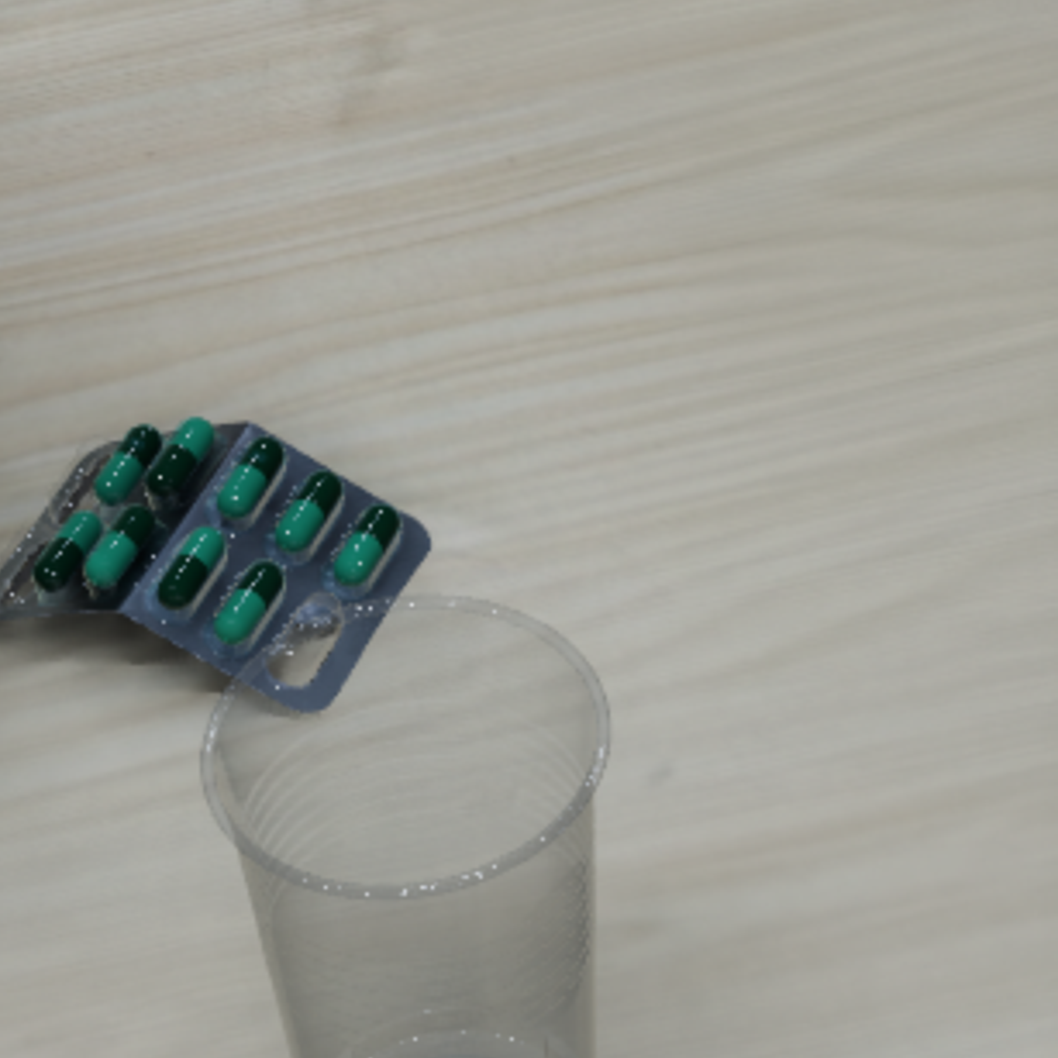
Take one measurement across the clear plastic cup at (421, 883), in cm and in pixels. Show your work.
Physical size ≈ 5.9 cm
Edge pixels: (244, 883), (595, 883)
Apparent size = 595 - 244 = 351 px
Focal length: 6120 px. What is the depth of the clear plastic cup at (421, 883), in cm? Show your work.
Distance from the camera = focal length * physical size / apparent size = 6120 * 5.9 / 351 = 102.9 cm
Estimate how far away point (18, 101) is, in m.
1.32
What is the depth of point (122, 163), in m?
1.30
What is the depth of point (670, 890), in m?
1.12
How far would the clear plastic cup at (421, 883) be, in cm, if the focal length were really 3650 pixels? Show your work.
Distance from the camera = focal length * physical size / apparent size = 3650 * 5.9 / 351 = 61.4 cm
